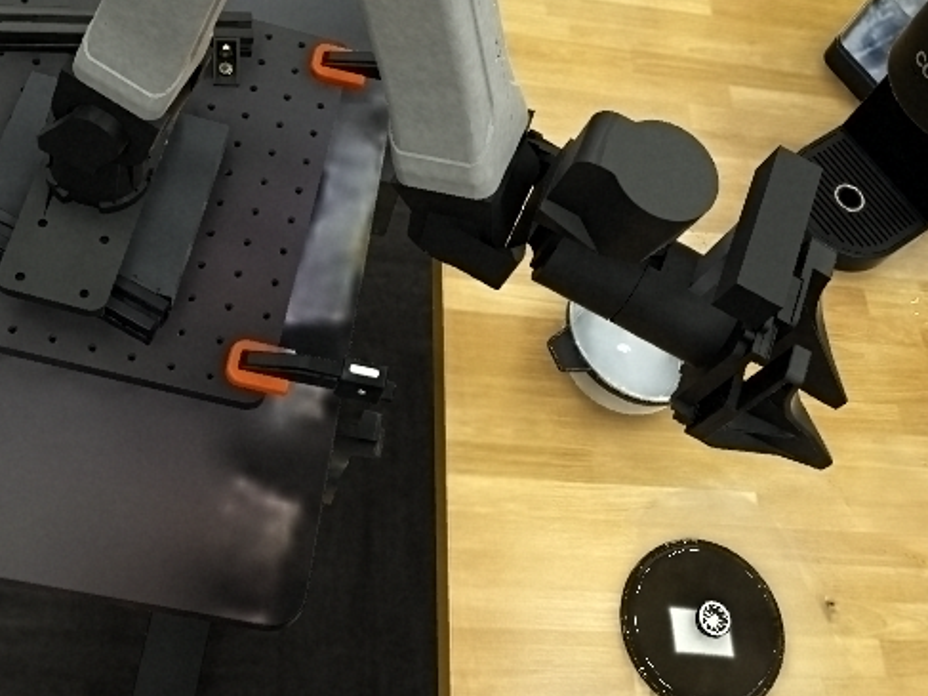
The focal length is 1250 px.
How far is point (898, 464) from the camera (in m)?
1.006
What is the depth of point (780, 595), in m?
0.927
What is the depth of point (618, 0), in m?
1.193
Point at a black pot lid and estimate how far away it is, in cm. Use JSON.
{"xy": [681, 624], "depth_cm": 88.5}
